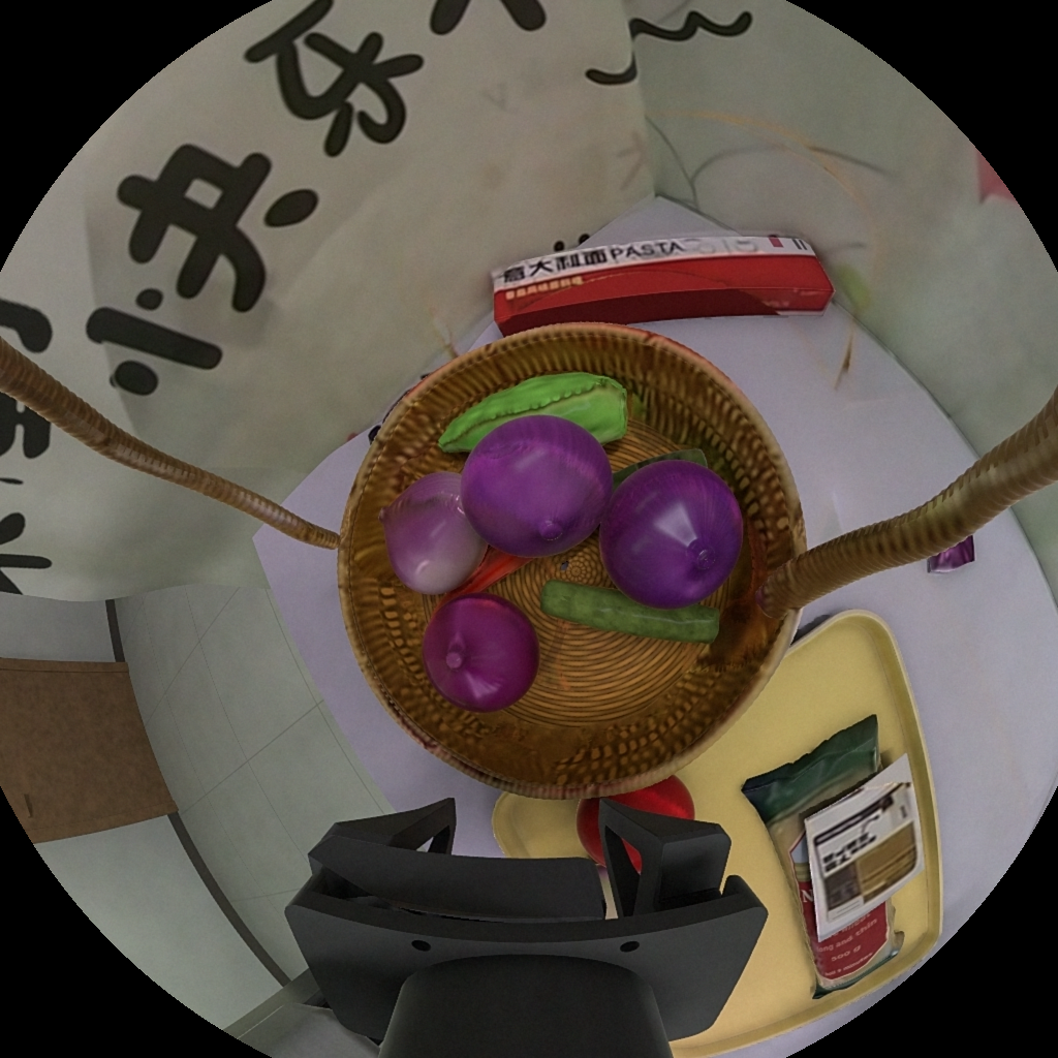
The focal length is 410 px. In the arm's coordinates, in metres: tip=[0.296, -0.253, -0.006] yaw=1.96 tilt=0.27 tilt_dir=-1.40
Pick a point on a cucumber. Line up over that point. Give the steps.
Cucumber: at (583, 611)
Going straight down, the gripper lands at: (559, 757)
Gap right in the image ≈ 0.012 m
Gap up in the image ≈ 0.087 m
Image right, in the arm's axes = (cos(yaw), sin(yaw)) = (cos(1.96), sin(1.96)) = (-0.379, 0.925)
Image up, in the arm's axes = (-sin(yaw), cos(yaw)) = (-0.925, -0.379)
Move = gap right × image right + gap up × image up = 0.012 × (-0.379, 0.925) + 0.087 × (-0.925, -0.379) = (-0.085, -0.022) m
New position = tip + move = (0.296, -0.253) + (-0.085, -0.022) = (0.211, -0.275) m
Distance to move = √((-0.085)² + (-0.022)²) = 0.088 m
Already lined up (within 0.02 m)? 0.088 ≥ 0.02, so no
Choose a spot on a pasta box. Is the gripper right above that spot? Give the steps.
Pasta box: at (693, 276)
Going straight down, the gripper lands at: (559, 757)
Gap right in the image ≈ 0.109 m
Gap up in the image ≈ 0.328 m
Image right, in the arm's axes = (cos(yaw), sin(yaw)) = (cos(1.96), sin(1.96)) = (-0.379, 0.925)
Image up, in the arm's axes = (-sin(yaw), cos(yaw)) = (-0.925, -0.379)
Move = gap right × image right + gap up × image up = 0.109 × (-0.379, 0.925) + 0.328 × (-0.925, -0.379) = (-0.345, -0.023) m
New position = tip + move = (0.296, -0.253) + (-0.345, -0.023) = (-0.049, -0.276) m
Distance to move = √((-0.345)² + (-0.023)²) = 0.346 m
Lined up (within 0.02 m)? 0.346 ≥ 0.02, so no
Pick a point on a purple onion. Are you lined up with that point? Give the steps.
Purple onion: at (656, 519)
Going straight down, the gripper lands at: (559, 757)
Gap right in the image ≈ 0.054 m
Gap up in the image ≈ 0.131 m
Image right, in the arm's axes = (cos(yaw), sin(yaw)) = (cos(1.96), sin(1.96)) = (-0.379, 0.925)
Image up, in the arm's axes = (-sin(yaw), cos(yaw)) = (-0.925, -0.379)
Move = gap right × image right + gap up × image up = 0.054 × (-0.379, 0.925) + 0.131 × (-0.925, -0.379) = (-0.142, 0.000) m
New position = tip + move = (0.296, -0.253) + (-0.142, 0.000) = (0.154, -0.253) m
Distance to move = √((-0.142)² + 0.000²) = 0.142 m
Lined up (within 0.02 m)? 0.142 ≥ 0.02, so no
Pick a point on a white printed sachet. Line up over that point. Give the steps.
White printed sachet: at (846, 834)
Going straight down, the gripper lands at: (559, 757)
Gap right in the image ≈ 0.198 m
Gap up in the image ≈ -0.078 m
Image right, in the arm's axes = (cos(yaw), sin(yaw)) = (cos(1.96), sin(1.96)) = (-0.379, 0.925)
Image up, in the arm's axes = (-sin(yaw), cos(yaw)) = (-0.925, -0.379)
Move = gap right × image right + gap up × image up = 0.198 × (-0.379, 0.925) + (-0.078) × (-0.925, -0.379) = (-0.003, 0.213) m
New position = tip + move = (0.296, -0.253) + (-0.003, 0.213) = (0.293, -0.040) m
Distance to move = √((-0.003)² + 0.213²) = 0.213 m
Already lined up (within 0.02 m)? 0.213 ≥ 0.02, so no
